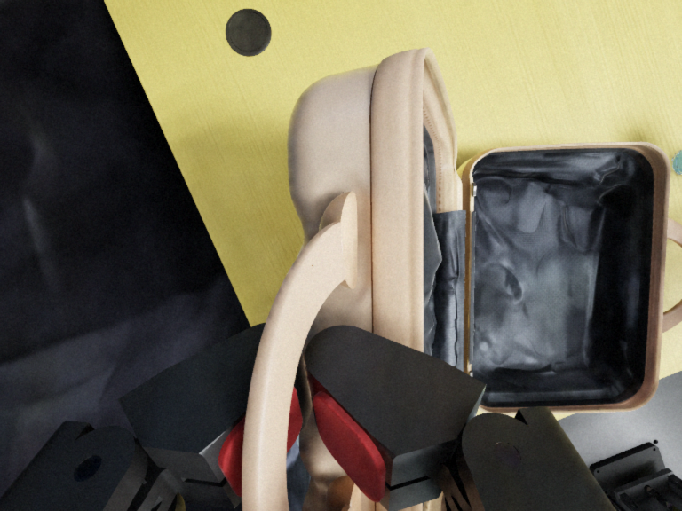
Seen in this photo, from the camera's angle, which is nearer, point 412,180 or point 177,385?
point 177,385

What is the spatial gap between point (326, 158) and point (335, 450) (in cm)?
11.5

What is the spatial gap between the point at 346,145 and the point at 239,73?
13.61 inches

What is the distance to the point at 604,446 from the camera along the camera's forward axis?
0.792 meters

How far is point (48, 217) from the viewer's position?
48.4 cm

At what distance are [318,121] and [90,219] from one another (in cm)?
58.8

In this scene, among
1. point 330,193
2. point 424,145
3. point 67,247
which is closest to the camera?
point 330,193

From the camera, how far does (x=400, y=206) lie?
0.414ft

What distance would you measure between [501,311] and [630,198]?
20.1 cm

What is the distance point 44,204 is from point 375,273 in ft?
1.924

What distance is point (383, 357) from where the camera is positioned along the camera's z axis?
104 millimetres

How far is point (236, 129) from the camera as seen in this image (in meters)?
0.406

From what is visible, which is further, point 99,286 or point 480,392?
point 99,286

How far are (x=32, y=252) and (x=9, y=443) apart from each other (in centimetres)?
24.1

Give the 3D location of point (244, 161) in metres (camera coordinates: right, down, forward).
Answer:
(-0.124, -0.121, 0.409)

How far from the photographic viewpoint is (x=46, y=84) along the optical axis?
504 mm

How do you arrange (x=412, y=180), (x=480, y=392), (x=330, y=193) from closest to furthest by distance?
(x=480, y=392) → (x=412, y=180) → (x=330, y=193)

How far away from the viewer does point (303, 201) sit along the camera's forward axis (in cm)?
15.5

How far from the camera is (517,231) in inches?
16.15

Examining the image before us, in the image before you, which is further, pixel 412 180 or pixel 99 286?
pixel 99 286

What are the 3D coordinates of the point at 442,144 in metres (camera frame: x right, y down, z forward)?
(0.098, -0.108, 0.307)

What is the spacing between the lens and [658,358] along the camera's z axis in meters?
0.362

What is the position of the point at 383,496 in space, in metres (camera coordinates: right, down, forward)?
(0.013, 0.072, 0.095)
